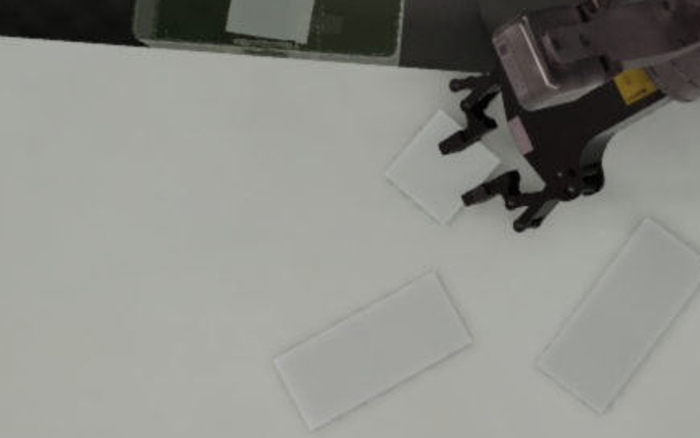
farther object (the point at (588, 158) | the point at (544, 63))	the point at (588, 158)
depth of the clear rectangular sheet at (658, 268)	1227 mm
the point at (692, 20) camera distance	1055 mm
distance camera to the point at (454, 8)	1760 mm
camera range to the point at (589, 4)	1026 mm
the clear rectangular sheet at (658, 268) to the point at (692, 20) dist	213 mm
